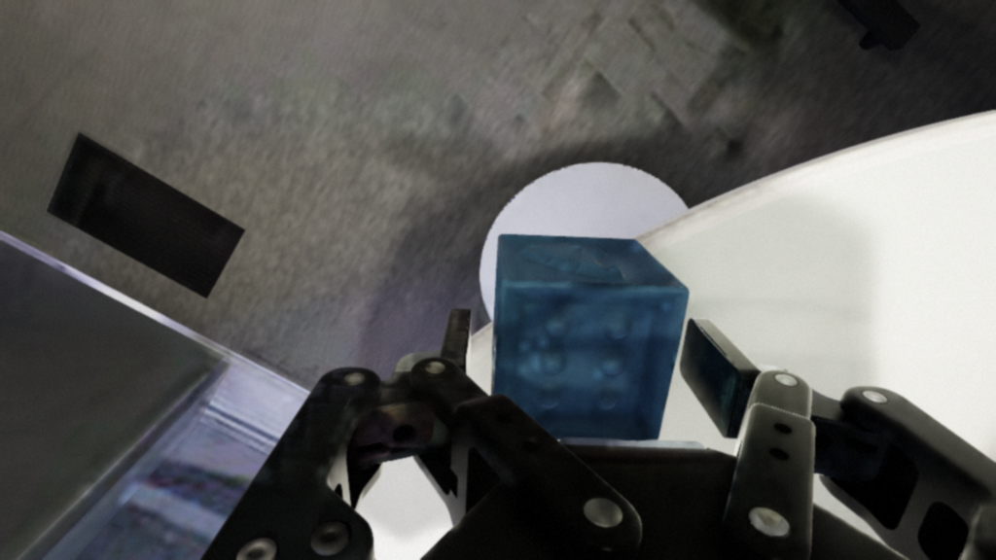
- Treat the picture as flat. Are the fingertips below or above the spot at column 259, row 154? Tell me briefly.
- The fingertips appear below the spot at column 259, row 154 in the picture.
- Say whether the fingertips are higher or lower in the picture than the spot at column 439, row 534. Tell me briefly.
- In the picture, the fingertips appear higher than the spot at column 439, row 534.
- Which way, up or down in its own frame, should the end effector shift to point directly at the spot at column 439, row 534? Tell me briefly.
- It's down in the gripper's frame.
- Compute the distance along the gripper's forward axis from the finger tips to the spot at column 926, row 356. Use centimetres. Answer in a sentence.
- Depth-wise, along the approach, the spot at column 926, row 356 lies in front of the fingers by 3cm.
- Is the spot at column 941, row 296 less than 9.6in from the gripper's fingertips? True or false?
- True
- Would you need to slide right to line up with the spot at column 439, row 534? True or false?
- False
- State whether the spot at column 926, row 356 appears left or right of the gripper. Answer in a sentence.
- Aligning the TCP with the spot at column 926, row 356 requires a shift to the right.
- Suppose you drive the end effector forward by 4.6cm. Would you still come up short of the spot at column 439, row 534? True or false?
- False
